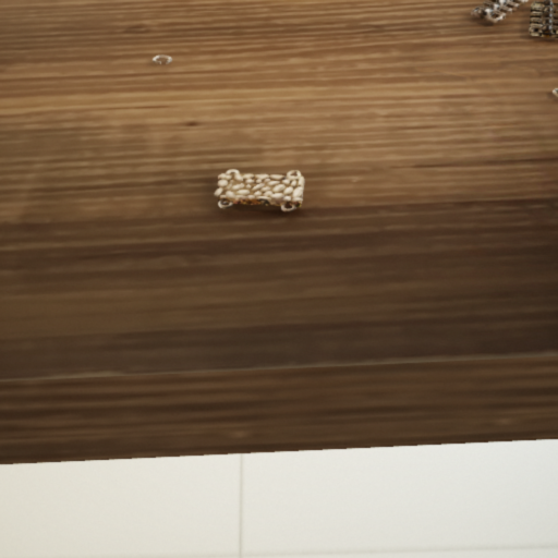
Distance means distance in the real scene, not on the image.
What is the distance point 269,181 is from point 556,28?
5.96 inches

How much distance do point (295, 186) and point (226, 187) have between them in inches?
0.89

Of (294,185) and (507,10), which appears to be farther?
(507,10)

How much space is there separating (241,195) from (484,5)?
16.3 cm

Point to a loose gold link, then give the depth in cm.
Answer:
(277,187), 31.9 cm

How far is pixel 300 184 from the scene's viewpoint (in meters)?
0.32

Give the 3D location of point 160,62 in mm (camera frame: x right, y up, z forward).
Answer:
(-46, 84, 384)

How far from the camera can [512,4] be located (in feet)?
1.35

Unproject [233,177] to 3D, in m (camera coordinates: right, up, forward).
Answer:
(-0.015, 0.034, 0.324)

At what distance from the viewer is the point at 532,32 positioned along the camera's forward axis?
1.290 ft

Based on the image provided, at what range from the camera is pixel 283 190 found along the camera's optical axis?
0.32 metres

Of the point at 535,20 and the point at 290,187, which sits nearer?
the point at 290,187

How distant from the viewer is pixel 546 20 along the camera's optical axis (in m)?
0.40

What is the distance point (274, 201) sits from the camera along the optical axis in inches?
12.39

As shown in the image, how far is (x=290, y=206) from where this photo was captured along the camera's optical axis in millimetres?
315

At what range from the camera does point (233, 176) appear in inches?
12.78

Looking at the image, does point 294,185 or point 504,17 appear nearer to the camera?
point 294,185

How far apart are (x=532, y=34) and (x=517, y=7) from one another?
2.3cm
